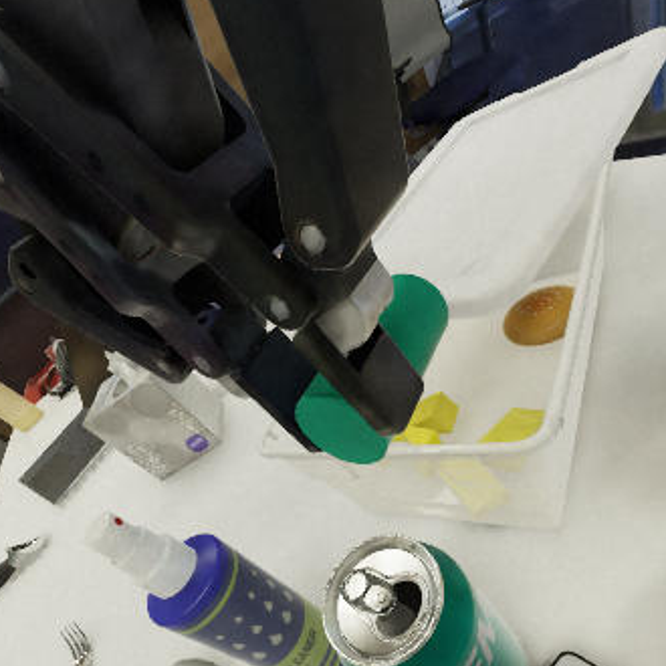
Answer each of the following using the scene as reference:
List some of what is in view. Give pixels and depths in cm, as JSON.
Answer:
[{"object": "green soda can", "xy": [451, 640], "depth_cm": 12.0}, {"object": "grey patterned tissue box", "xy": [126, 400], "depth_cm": 51.5}, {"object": "green roller", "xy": [356, 440], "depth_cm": 11.5}]

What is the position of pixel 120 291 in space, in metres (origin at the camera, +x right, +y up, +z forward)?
(-0.051, 0.005, 0.107)

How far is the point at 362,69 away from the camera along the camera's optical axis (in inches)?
3.00

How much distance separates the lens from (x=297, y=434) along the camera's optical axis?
0.413 ft

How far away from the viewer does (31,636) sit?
439mm

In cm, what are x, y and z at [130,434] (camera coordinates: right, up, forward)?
(-26.9, -15.3, 53.2)

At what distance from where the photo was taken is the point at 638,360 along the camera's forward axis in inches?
12.32

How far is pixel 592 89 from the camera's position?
41.9cm

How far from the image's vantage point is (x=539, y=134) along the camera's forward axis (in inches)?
16.12

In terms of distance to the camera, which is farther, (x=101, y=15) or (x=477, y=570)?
(x=477, y=570)

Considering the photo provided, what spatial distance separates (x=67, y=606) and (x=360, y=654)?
1.750ft

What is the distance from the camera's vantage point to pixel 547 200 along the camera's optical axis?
29.8 centimetres

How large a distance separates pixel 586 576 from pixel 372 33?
0.264m

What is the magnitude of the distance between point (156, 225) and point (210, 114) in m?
0.024

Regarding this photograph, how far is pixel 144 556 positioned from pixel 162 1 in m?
0.181

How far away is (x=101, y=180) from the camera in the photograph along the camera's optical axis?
8.8cm

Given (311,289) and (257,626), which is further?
(257,626)

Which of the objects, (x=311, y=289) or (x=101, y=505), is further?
(x=101, y=505)
